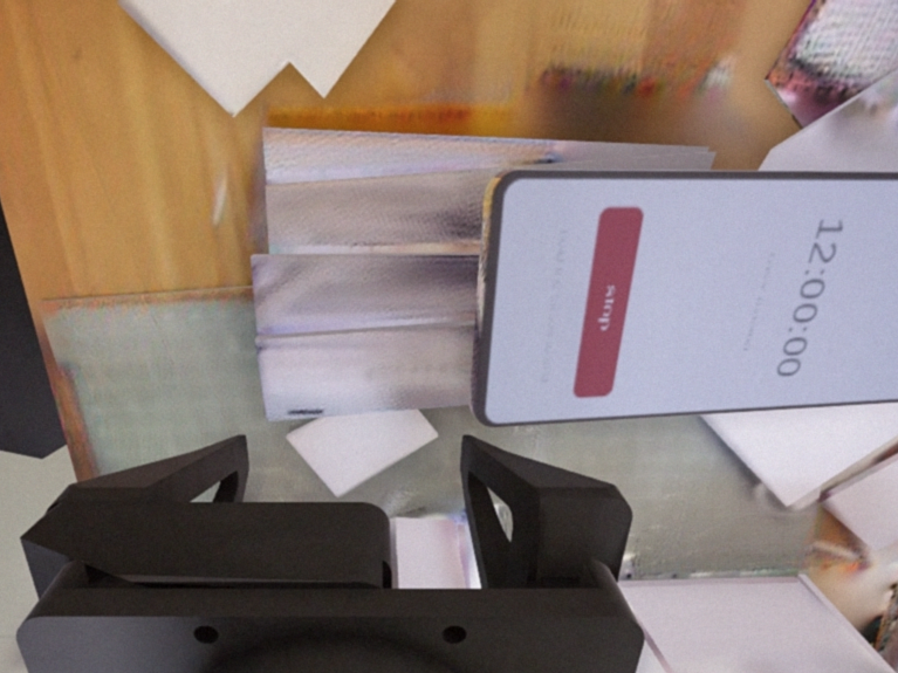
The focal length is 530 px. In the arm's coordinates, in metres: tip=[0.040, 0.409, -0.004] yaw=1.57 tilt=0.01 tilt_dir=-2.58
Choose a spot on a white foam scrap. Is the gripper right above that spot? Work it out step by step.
White foam scrap: at (883, 503)
Where the gripper would land: (356, 432)
Error right in the image ~ 0.214 m
Error up in the image ~ -0.034 m
Image right, in the arm's axes = (cos(yaw), sin(yaw)) = (cos(1.57), sin(1.57)) = (0.001, 1.000)
Image up, in the arm's axes = (-sin(yaw), cos(yaw)) = (-1.000, 0.001)
Move = error right * image right + error up * image up = 0.214 * (0.001, 1.000) + (-0.034) * (-1.000, 0.001) = (0.034, 0.214) m
Goal = tip + move = (0.040, 0.409) + (0.034, 0.214) = (0.074, 0.623) m
Length of the move = sqrt(0.034**2 + 0.214**2) = 0.217 m
Lined up (within 0.02 m)? 0.217 >= 0.02, so no
